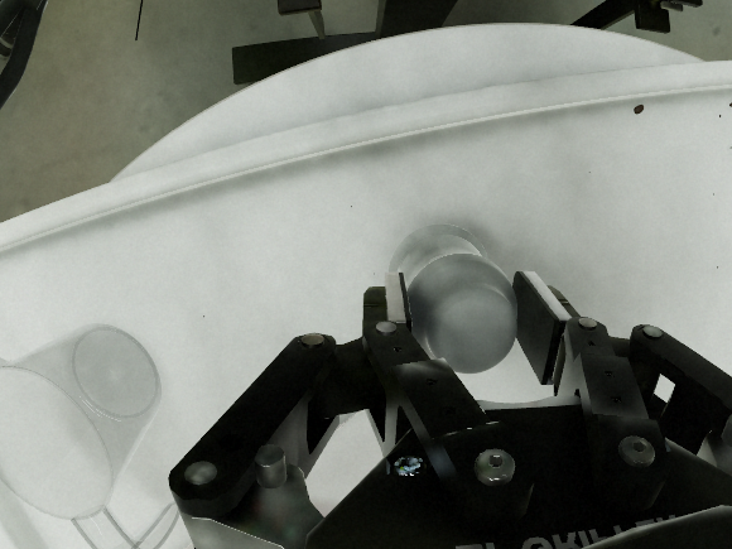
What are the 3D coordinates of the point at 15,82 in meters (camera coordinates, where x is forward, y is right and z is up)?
(0.077, -0.071, 0.039)

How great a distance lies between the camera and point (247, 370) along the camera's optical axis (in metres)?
0.251

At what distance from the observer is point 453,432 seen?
81 mm

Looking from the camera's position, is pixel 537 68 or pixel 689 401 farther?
pixel 537 68

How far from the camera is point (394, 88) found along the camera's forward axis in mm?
222

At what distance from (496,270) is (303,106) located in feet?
0.415

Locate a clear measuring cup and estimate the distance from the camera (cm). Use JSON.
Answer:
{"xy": [76, 446], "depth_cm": 22.8}

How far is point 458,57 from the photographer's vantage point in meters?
0.218

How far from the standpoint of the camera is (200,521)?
7.4 centimetres

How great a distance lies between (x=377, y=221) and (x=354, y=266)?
25 millimetres

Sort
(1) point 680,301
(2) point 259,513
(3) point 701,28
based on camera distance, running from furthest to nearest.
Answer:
(3) point 701,28, (1) point 680,301, (2) point 259,513

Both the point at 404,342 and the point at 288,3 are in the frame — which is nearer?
the point at 404,342

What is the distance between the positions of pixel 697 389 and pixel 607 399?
0.033 metres

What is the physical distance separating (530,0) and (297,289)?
911 millimetres

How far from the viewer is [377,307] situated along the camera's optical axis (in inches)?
5.82

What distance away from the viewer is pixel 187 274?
0.781 ft

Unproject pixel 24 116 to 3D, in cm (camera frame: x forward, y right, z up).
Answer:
(90.0, -78.2, 36.6)

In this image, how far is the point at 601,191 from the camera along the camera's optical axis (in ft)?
0.747
